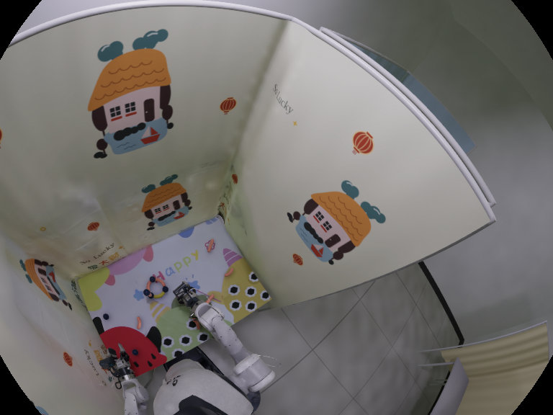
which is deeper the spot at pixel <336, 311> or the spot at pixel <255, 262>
the spot at pixel <336, 311>

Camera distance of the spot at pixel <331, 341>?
5.8 feet

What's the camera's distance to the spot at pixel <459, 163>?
1.1 feet

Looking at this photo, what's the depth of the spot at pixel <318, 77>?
1.6 feet

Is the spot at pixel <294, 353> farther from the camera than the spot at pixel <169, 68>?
yes

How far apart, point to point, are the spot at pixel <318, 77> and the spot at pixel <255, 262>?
3.4 feet

